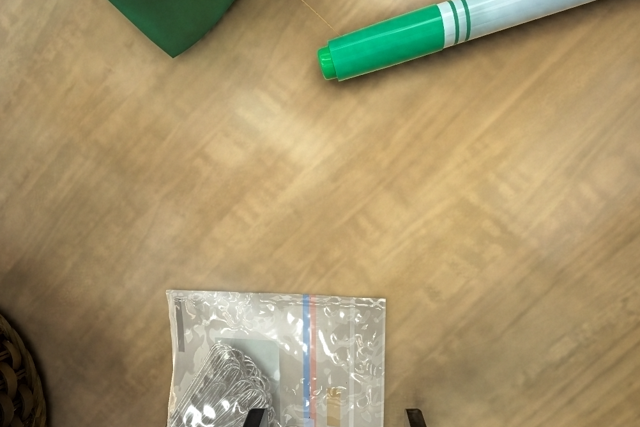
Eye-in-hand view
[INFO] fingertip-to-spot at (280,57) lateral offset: 2 centimetres to the left
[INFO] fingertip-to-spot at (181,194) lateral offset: 7 centimetres to the left
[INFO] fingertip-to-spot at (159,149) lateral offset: 8 centimetres to the left
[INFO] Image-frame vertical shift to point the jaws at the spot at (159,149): up
